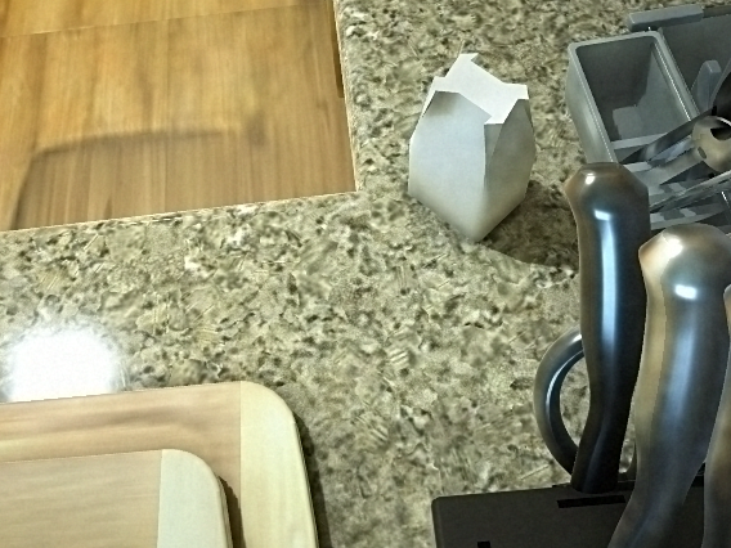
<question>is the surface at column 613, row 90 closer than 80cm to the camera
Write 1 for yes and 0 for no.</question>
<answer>1</answer>
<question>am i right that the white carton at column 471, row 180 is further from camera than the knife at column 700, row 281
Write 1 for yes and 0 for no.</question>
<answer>1</answer>
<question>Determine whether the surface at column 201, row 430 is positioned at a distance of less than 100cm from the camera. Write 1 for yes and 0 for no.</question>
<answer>1</answer>
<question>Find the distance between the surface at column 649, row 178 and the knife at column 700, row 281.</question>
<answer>Approximately 27cm</answer>
